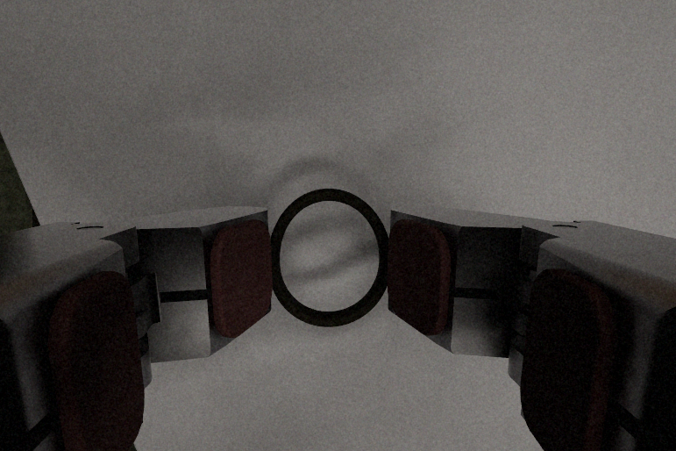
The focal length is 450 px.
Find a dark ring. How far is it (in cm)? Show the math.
Position in the image: (336, 317)
Opposite edges: (329, 188), (329, 327)
Apparent size = 327 - 188 = 139 px
Physical size: about 4.7 cm
Depth = focal length * physical size / apparent size = 450 * 4.7 / 139 = 15.2 cm
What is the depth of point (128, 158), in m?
0.168
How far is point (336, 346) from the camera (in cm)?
19.1
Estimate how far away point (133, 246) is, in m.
0.094
